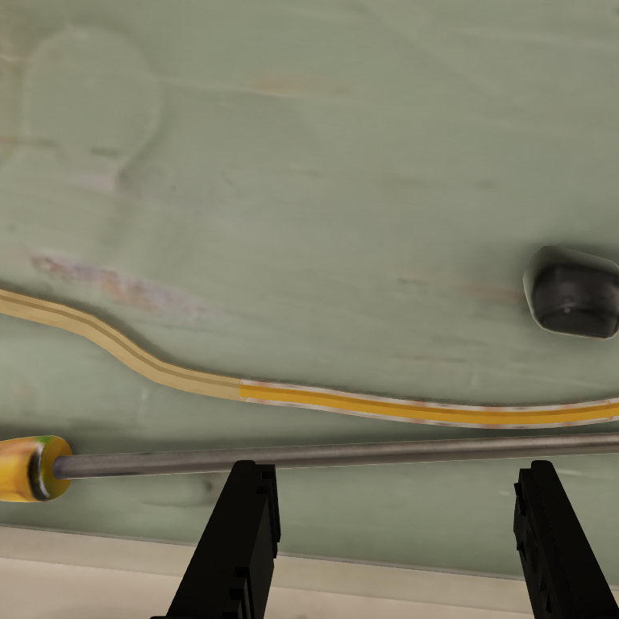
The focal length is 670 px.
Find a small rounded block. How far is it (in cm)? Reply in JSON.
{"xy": [562, 275], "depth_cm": 17.7}
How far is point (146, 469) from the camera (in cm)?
21.5
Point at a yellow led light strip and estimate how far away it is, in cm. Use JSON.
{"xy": [567, 411], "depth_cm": 20.7}
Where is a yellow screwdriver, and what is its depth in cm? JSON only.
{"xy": [1, 467], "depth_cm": 21.1}
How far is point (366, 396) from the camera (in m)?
0.210
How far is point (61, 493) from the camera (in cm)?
22.1
